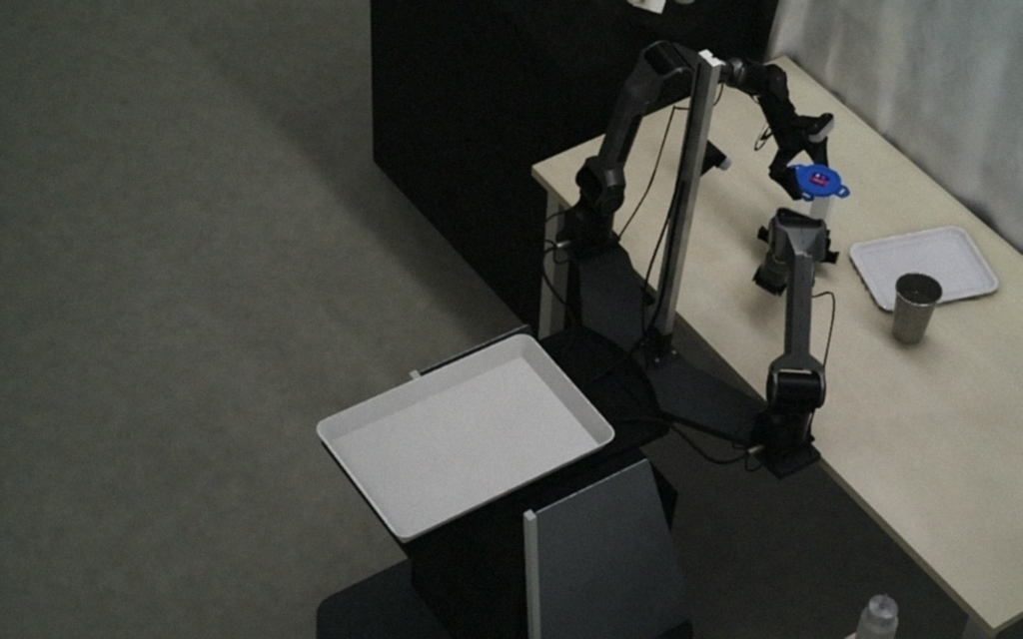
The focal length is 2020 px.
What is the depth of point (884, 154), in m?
4.251
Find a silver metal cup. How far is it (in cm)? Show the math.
Position in the image: (925, 289)
Endpoints: (896, 339), (925, 273)
Size in pixels = sqrt((925 - 896)**2 + (339 - 273)**2) = 72 px
Physical size ~ 14.0 cm
Distance = focal length * physical size / size in pixels = 2020 * 14.0 / 72 = 392.8 cm
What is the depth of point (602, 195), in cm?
381.8
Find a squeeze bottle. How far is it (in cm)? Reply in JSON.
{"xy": [880, 618], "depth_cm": 332.8}
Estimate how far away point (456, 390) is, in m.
3.702
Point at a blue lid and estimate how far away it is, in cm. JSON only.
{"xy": [808, 180], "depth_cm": 393.0}
